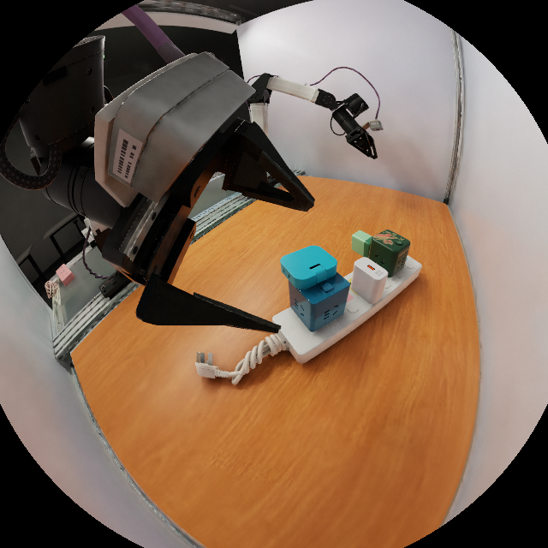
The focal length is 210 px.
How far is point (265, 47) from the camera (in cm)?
59.5
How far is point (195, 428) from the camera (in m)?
0.204
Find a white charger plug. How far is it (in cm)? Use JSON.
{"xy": [372, 292], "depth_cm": 27.5}
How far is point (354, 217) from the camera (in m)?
0.559
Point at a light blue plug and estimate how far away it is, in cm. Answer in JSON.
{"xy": [303, 265], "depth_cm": 25.9}
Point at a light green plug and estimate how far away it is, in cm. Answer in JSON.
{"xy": [363, 250], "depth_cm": 36.2}
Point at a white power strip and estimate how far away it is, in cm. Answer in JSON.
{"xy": [288, 318], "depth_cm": 29.2}
